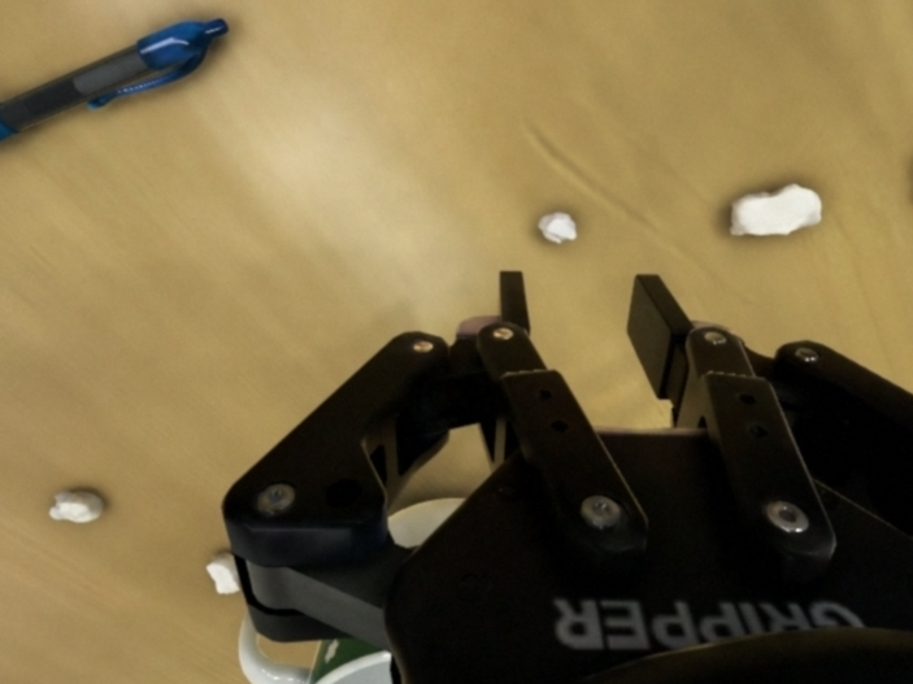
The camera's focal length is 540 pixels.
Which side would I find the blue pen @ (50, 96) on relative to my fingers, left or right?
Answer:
Hmm, left.
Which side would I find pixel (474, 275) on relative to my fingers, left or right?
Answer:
Hmm, left.
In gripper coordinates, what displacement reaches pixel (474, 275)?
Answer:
Move the gripper 33 mm left, 14 mm down and 49 mm forward.
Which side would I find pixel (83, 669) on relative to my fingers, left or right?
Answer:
Hmm, left.
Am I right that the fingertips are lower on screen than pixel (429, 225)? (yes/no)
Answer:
Yes.
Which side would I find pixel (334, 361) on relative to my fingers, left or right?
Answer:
Hmm, left.
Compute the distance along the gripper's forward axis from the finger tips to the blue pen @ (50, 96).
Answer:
Still 37 mm.
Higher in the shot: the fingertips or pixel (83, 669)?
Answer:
In the shot, the fingertips appear higher than pixel (83, 669).
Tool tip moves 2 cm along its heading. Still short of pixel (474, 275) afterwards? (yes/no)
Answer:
yes
